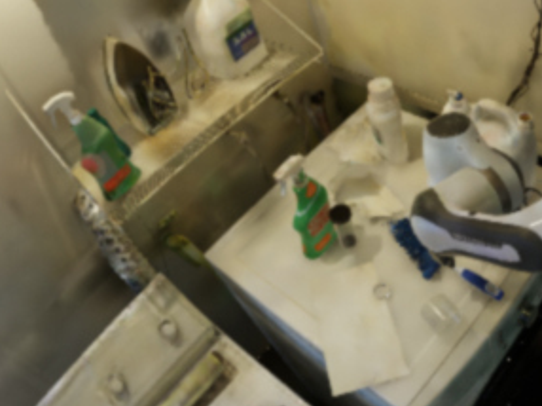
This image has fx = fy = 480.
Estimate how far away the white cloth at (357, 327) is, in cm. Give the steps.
Physical span ~ 15.0 cm
Opposite edges: (322, 339), (392, 317)
Apparent span = sqrt((392 - 322)**2 + (339 - 317)**2) = 73 px
Distance = focal length * physical span / apparent span = 480 * 15.0 / 73 = 98.6 cm
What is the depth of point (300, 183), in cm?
96.2
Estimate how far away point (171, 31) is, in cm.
114.7
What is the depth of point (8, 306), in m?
1.11
